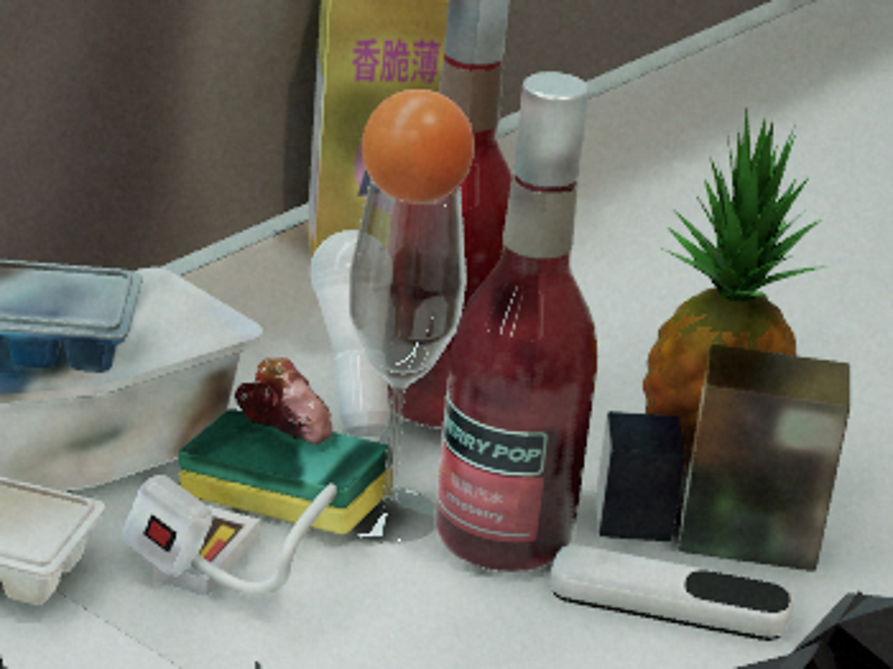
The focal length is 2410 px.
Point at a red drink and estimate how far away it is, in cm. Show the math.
Location: (483, 494)
Edges: (502, 571), (552, 71)
Size in pixels = √((552 − 502)² + (571 − 71)²) = 502 px
Physical size ≈ 28.2 cm
Depth = focal length × physical size ÷ size in pixels = 2410 × 28.2 ÷ 502 = 135.4 cm
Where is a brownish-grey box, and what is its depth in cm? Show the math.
Location: (782, 491)
Edges: (749, 561), (783, 355)
Size in pixels = √((783 − 749)² + (561 − 355)²) = 209 px
Physical size ≈ 12.0 cm
Depth = focal length × physical size ÷ size in pixels = 2410 × 12.0 ÷ 209 = 138.4 cm
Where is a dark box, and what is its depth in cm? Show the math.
Location: (641, 506)
Edges: (631, 538), (649, 413)
Size in pixels = √((649 − 631)² + (538 − 413)²) = 126 px
Physical size ≈ 7.3 cm
Depth = focal length × physical size ÷ size in pixels = 2410 × 7.3 ÷ 126 = 139.6 cm
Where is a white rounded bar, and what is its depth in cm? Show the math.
Location: (585, 573)
Edges: (551, 569), (790, 615)
Size in pixels = √((790 − 551)² + (615 − 569)²) = 243 px
Physical size ≈ 13.3 cm
Depth = focal length × physical size ÷ size in pixels = 2410 × 13.3 ÷ 243 = 131.9 cm
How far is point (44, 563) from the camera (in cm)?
128.1
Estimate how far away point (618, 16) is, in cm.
190.8
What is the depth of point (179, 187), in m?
1.584
